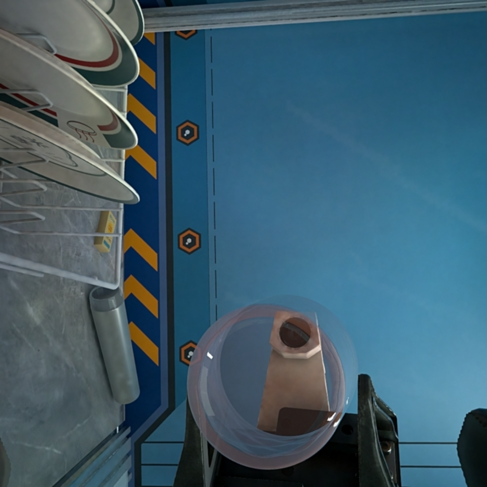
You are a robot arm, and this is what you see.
**Question:** Which way must you shift to be aligned with the white dish rack at (16, 261): left or right?
**Answer:** left

**Question:** Find: distance between gripper tips and the pink cup.
**Answer:** 9.0 cm

**Question:** Figure out the three-component gripper-frame offset to the spot at pixel (94, 42).
**Answer:** left 10.9 cm; up 2.8 cm; forward 34.6 cm

